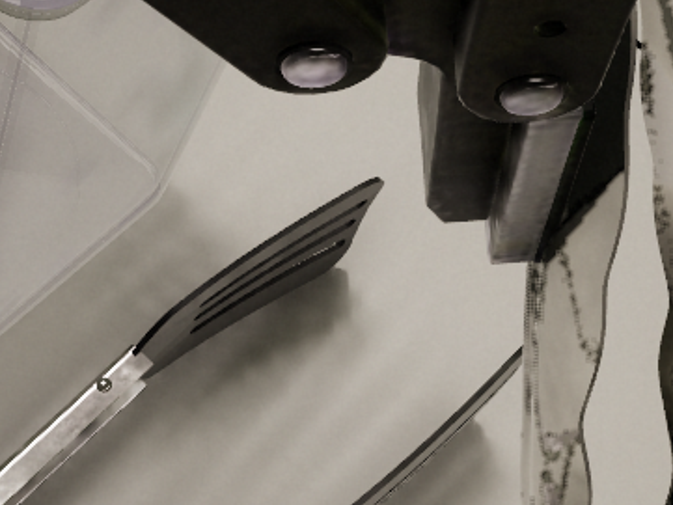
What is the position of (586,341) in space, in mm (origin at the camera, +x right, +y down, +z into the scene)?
(25, 9, 152)

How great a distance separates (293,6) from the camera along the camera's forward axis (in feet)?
0.366

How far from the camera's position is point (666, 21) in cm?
16.8

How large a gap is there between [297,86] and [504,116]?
0.018 meters

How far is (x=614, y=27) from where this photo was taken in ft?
0.379

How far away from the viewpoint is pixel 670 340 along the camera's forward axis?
0.610 ft

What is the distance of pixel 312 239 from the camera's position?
1.402ft

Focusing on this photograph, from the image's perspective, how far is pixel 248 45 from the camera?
0.116 m

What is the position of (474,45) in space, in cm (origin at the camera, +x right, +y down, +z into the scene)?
(1.1, -1.6, 11.7)

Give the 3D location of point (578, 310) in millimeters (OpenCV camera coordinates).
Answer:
(25, 6, 152)

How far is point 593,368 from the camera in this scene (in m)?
0.153

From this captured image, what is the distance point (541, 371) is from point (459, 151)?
30 millimetres

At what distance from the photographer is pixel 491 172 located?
0.498 ft

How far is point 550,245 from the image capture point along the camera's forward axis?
0.518ft
